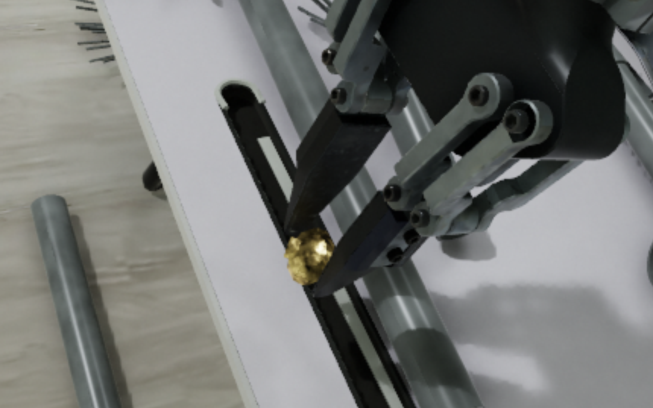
Where along the depth axis is the long gray pipe at pixel [59, 269], counting from the camera, in inches? Answer in JSON.
=> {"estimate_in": 20.5}
What's the depth of the surface at [545, 202] in this frame, in inches? Answer in JSON.
=> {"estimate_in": 13.5}
What's the 3D distance the surface at [407, 0] to the surface at [398, 223], in inches? Answer in JSON.
=> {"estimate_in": 2.5}
In terms of distance to the camera, which is greater: the surface at [468, 246] or the surface at [398, 223]? Answer in JSON.
=> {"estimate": "surface at [468, 246]"}
What's farther from the viewpoint: the surface at [407, 0] or the surface at [638, 310]? Answer in JSON.
=> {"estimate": "surface at [638, 310]"}
